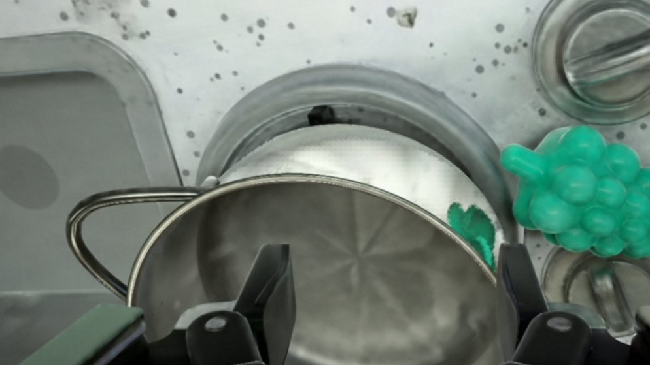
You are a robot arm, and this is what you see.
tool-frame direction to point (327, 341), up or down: down
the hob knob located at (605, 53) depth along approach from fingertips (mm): 74
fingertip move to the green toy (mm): 62 right / 3 up / 59 forward
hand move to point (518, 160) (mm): 39 right / 6 up / 69 forward
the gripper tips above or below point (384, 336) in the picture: above
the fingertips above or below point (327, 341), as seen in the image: above
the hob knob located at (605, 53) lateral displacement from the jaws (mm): 66 right
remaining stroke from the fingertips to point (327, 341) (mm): 96
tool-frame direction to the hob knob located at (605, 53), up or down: up
